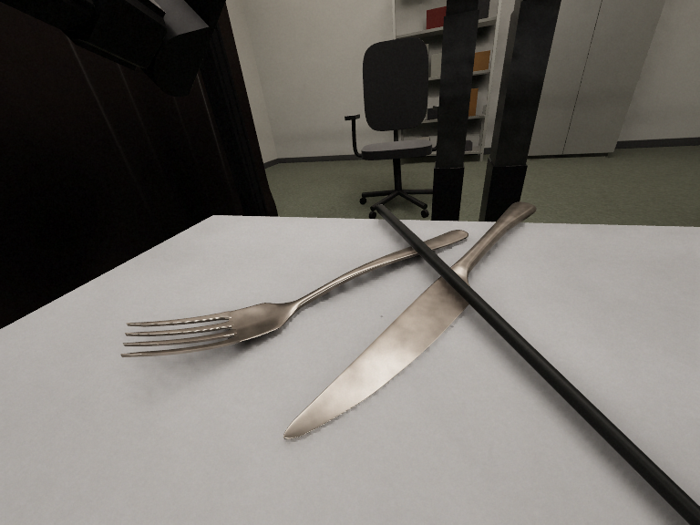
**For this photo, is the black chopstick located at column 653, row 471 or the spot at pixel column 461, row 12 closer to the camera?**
The black chopstick located at column 653, row 471 is closer.

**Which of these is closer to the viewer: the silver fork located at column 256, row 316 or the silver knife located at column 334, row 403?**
The silver knife is nearer the lens.

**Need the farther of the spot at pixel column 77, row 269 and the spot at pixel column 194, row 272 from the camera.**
It's the spot at pixel column 77, row 269.

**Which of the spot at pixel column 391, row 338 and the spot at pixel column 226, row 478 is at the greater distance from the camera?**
The spot at pixel column 391, row 338 is further.

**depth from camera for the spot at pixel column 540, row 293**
Depth: 0.135 m.

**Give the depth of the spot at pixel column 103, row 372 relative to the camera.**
About 0.121 m.

